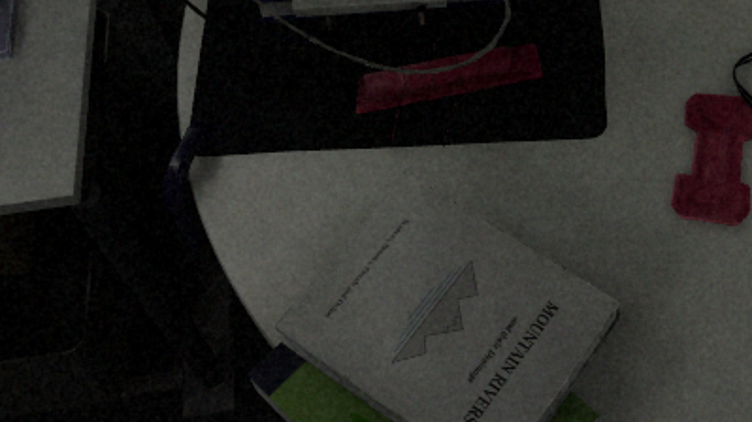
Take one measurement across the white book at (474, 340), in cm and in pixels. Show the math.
Actual span ≈ 23.8 cm
Opposite edges: (340, 248), (563, 402)
Apparent span = √((563 − 340)² + (402 − 248)²) = 271 px
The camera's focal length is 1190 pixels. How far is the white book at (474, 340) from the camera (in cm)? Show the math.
Distance from the camera = focal length × actual span ÷ apparent span = 1190 × 23.8 ÷ 271 = 104.5 cm
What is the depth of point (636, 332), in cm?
108.9
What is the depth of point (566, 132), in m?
1.210
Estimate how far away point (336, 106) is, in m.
1.235
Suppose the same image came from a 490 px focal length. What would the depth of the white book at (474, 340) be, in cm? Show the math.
Distance from the camera = focal length × actual span ÷ apparent span = 490 × 23.8 ÷ 271 = 43.0 cm
